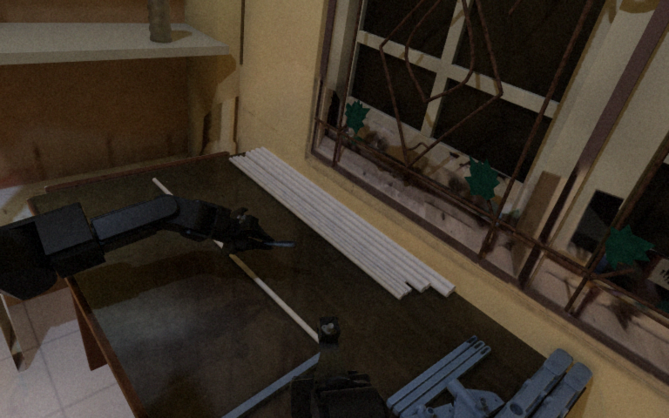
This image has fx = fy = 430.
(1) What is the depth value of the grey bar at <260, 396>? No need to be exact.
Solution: 74 cm
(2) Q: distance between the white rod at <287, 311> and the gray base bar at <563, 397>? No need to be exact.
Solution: 55 cm
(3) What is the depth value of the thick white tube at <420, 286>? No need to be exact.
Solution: 103 cm
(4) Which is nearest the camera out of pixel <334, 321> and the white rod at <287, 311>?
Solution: pixel <334, 321>
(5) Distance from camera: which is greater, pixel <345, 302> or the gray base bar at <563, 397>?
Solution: pixel <345, 302>
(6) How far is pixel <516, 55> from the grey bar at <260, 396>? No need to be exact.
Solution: 83 cm
